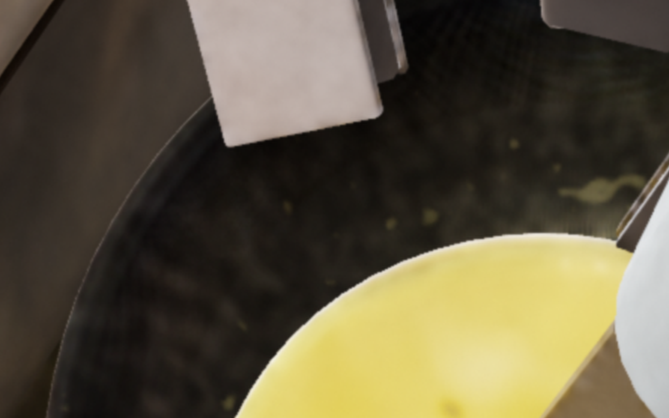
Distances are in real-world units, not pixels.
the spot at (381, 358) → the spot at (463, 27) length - 9.6cm
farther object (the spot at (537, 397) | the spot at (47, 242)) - the spot at (47, 242)
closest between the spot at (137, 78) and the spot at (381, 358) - the spot at (381, 358)
